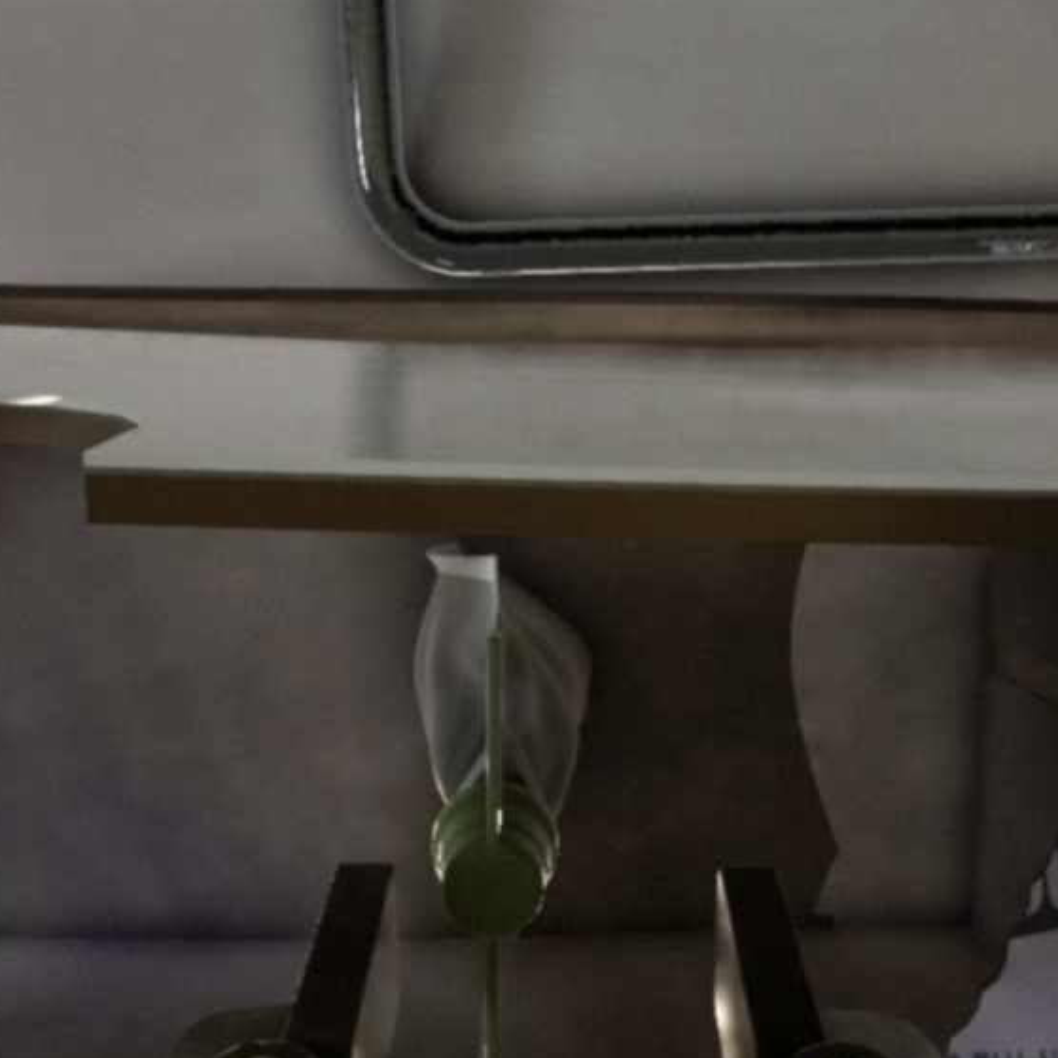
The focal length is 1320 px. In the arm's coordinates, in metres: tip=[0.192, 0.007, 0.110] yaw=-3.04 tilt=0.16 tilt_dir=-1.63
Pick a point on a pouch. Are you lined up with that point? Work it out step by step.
Pouch: at (476, 634)
Going straight down, the gripper lands at: (550, 797)
Error right in the picture ≈ -0.012 m
Error up in the picture ≈ 0.030 m
Picture right, in the arm's axes = (cos(yaw), sin(yaw)) = (cos(-3.04), sin(-3.04)) = (-0.995, -0.101)
Picture up, in the arm's axes = (-sin(yaw), cos(yaw)) = (0.101, -0.995)
Move = error right × picture right + error up × picture up = -0.012 × (-0.995, -0.101) + 0.030 × (0.101, -0.995) = (0.015, -0.029) m
Target = tip + move = (0.192, 0.007) + (0.015, -0.029) = (0.207, -0.022) m
Distance to move = √(0.015² + (-0.029)²) = 0.033 m
Lined up (within 0.02 m)? 0.033 ≥ 0.02, so no
